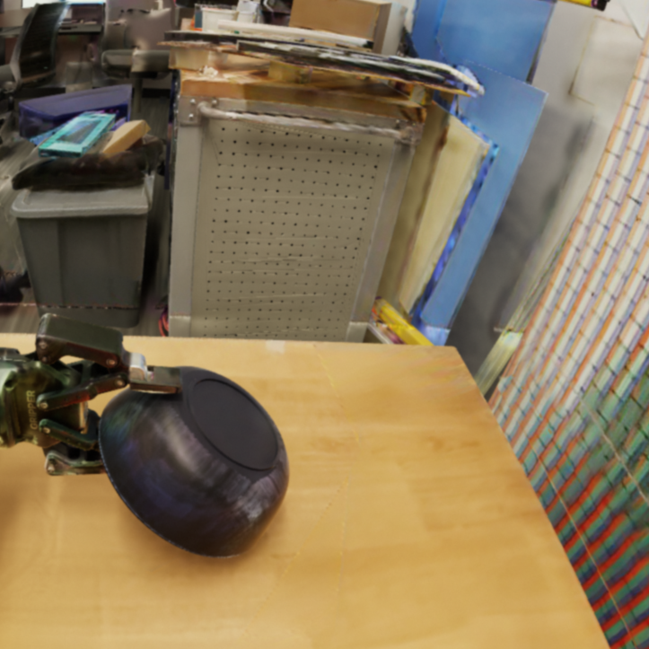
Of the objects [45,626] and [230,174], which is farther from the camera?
[230,174]

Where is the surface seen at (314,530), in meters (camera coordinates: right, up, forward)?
(-0.008, -0.181, 0.455)

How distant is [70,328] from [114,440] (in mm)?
89

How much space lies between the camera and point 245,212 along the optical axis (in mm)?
1125

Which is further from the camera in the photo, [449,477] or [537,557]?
[449,477]

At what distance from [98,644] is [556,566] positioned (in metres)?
0.42

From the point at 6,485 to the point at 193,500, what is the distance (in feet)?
0.70

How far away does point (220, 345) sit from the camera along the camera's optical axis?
645mm

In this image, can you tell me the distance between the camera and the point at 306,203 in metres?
1.15

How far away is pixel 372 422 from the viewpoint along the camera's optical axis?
1.917ft

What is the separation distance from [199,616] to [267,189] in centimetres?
90.4

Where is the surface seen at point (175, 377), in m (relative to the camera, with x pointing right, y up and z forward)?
(-0.105, -0.037, 0.369)

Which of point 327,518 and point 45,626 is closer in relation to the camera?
point 45,626

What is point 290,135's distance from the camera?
1.05 meters

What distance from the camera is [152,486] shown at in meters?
0.34

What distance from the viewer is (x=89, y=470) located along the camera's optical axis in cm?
38.6

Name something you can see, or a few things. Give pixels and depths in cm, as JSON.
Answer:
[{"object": "black bowl", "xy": [223, 461], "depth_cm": 36.1}]

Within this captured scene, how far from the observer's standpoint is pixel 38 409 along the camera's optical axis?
0.34m
